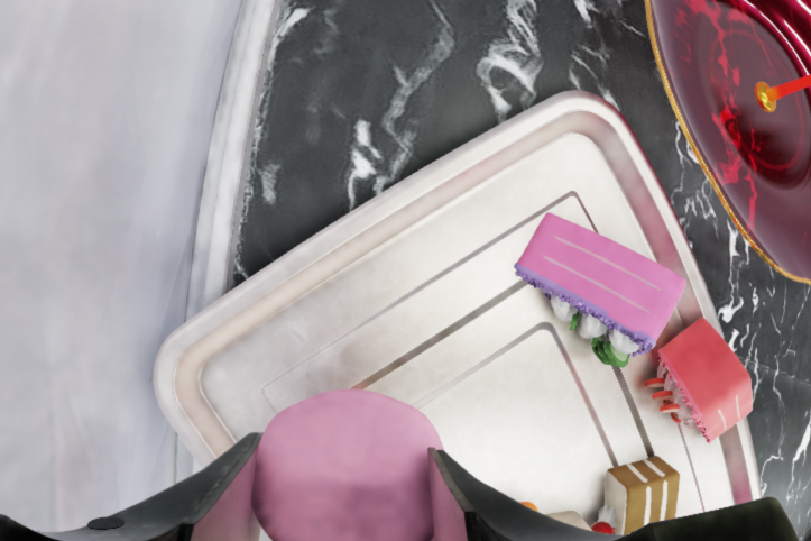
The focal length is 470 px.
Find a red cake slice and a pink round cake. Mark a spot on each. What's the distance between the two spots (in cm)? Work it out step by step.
Red cake slice: at (690, 387), depth ≈ 17.8 cm
Pink round cake: at (361, 491), depth ≈ 12.4 cm
Difference across the image ≈ 15.3 cm
Depth difference = 17.8 - 12.4 = 5.4 cm
Total distance = √(difference across the image² + depth difference²) = √(15.3² + 5.4²) = 16.2 cm
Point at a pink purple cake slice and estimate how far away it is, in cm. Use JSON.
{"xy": [619, 278], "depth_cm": 17.3}
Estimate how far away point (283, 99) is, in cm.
19.6
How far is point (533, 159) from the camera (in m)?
0.20
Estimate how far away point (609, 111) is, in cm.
18.3
